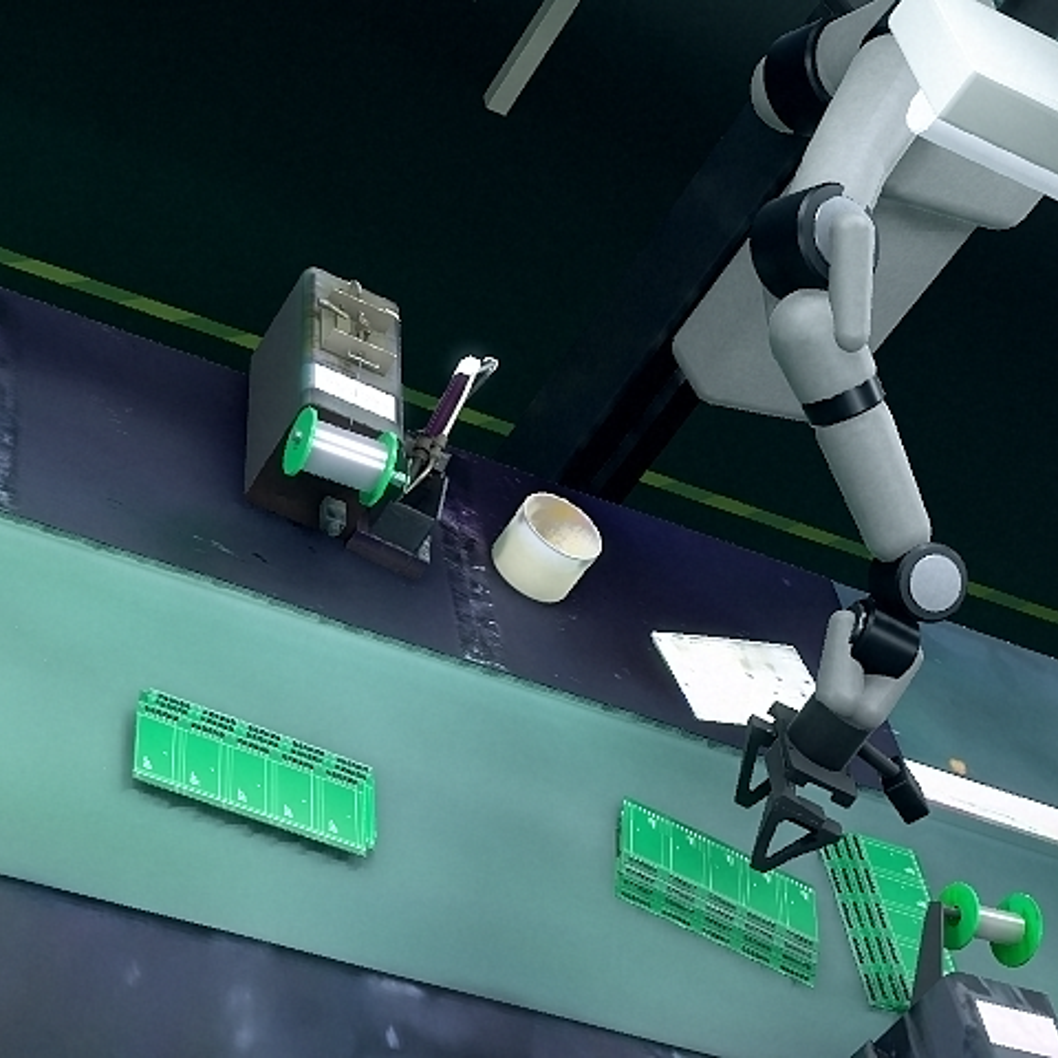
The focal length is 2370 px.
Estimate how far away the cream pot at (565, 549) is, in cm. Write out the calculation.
Physical span ~ 8.0 cm
Edges: (511, 520), (579, 575)
Apparent span = sqrt((579 - 511)**2 + (575 - 520)**2) = 87 px
Depth = focal length * physical span / apparent span = 2370 * 8.0 / 87 = 217.9 cm
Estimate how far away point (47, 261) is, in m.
3.531
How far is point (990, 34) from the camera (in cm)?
111.7
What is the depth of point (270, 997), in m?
1.651
